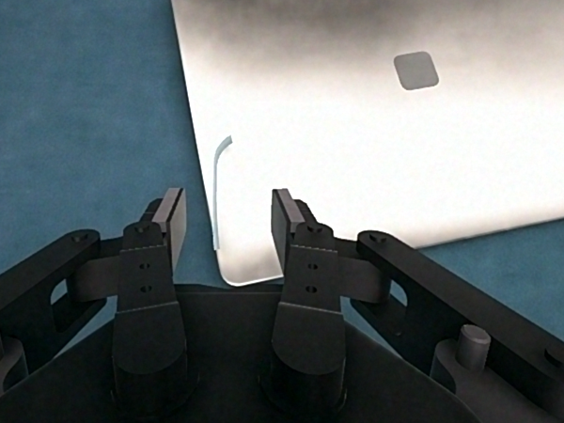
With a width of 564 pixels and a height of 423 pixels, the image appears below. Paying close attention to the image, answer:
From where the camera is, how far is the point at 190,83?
211mm

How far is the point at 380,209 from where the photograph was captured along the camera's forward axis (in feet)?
0.73

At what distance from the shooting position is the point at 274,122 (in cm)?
21.6

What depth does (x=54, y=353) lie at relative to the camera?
9.0 centimetres

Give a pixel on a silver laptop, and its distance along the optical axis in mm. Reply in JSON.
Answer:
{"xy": [344, 107], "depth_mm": 225}

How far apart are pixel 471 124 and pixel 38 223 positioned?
0.929 feet

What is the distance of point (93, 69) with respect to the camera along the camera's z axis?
212 mm

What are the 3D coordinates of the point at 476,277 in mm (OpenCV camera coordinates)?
(113, 36, 240)

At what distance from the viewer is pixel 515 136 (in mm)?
242

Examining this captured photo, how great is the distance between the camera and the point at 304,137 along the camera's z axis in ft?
0.72

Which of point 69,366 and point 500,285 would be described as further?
point 500,285

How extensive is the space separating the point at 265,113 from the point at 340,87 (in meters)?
0.05

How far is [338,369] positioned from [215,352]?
0.94 inches

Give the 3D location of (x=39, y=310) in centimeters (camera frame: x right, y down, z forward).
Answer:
(-6.1, 2.4, 8.2)

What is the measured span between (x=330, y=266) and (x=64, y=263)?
70mm

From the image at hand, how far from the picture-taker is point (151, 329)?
6.1 centimetres

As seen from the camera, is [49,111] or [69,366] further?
[49,111]
